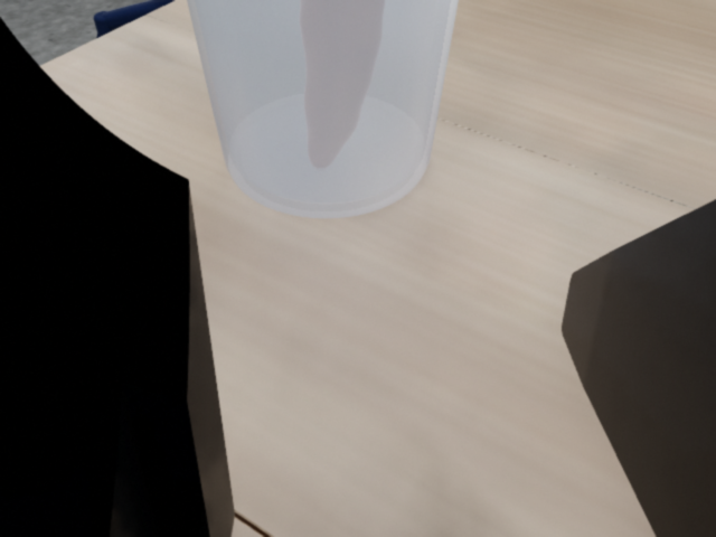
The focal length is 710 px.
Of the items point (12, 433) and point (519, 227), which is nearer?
point (12, 433)

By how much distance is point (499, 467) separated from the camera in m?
0.15

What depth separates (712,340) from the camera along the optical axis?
0.234ft

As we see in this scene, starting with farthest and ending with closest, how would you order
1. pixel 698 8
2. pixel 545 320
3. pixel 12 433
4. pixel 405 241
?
pixel 698 8 → pixel 405 241 → pixel 545 320 → pixel 12 433

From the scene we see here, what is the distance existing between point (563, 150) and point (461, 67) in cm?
6.1

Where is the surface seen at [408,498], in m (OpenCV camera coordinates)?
(0.010, 0.046, 0.144)

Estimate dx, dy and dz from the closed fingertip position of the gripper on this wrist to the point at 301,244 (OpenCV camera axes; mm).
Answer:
(-13, -12, 83)

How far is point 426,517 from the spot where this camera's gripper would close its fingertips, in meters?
0.05

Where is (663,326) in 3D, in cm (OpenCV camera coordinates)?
(3.5, 0.7, 8.1)

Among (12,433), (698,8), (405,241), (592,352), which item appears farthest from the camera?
(698,8)

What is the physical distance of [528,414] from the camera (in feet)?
0.52

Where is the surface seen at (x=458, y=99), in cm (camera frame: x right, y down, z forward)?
(3.6, -6.1, 25.6)

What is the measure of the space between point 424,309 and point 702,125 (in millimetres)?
133

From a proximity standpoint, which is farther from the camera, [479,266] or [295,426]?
[479,266]

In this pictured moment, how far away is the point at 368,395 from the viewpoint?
0.533ft

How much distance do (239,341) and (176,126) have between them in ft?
0.33

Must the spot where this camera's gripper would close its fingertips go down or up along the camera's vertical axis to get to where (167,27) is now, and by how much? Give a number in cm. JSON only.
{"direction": "up", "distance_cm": 10.5}

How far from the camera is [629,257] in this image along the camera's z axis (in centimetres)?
9.0

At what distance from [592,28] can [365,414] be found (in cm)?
21.4

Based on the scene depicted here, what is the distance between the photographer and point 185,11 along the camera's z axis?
30.5cm

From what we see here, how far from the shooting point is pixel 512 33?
0.29 meters

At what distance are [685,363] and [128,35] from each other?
269 mm

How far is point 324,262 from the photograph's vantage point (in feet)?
0.64

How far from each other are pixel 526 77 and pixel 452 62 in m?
0.03

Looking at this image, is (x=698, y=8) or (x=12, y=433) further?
(x=698, y=8)

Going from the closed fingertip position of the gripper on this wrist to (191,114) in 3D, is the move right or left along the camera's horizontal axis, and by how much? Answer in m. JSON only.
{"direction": "left", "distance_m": 0.055}

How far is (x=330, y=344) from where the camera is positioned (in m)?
0.17
